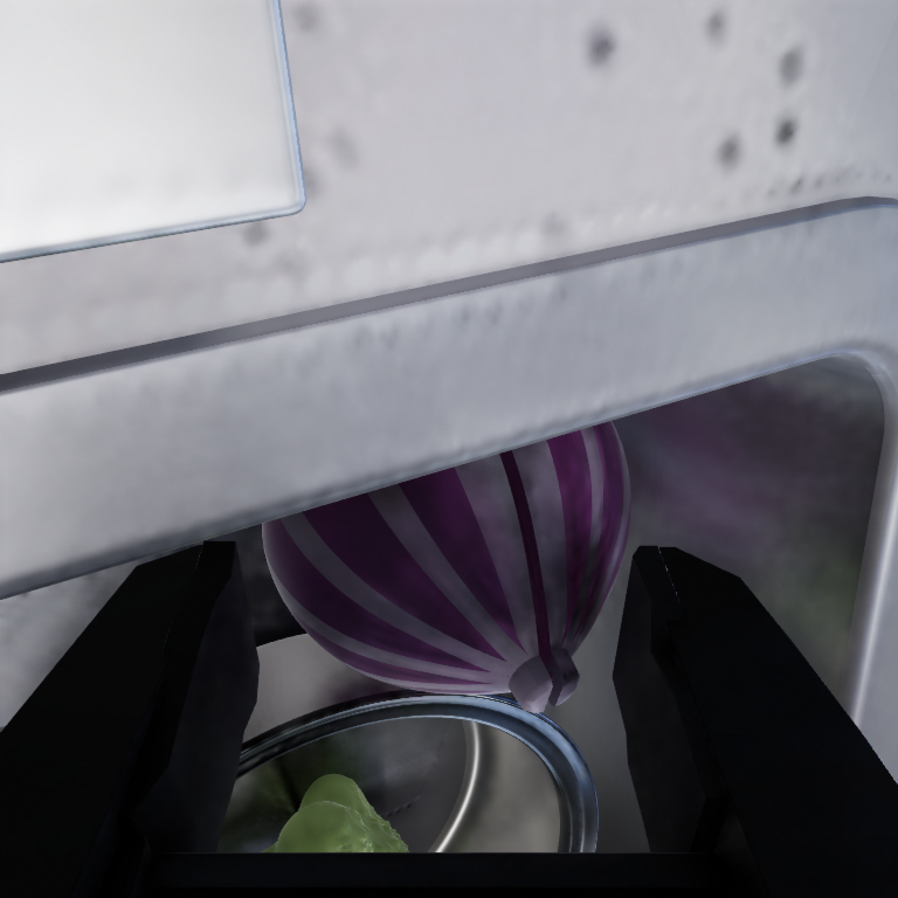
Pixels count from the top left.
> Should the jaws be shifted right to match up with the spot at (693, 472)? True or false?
True.
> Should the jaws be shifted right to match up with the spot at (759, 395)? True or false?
True.
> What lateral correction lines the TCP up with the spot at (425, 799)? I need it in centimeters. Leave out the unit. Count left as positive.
0.3
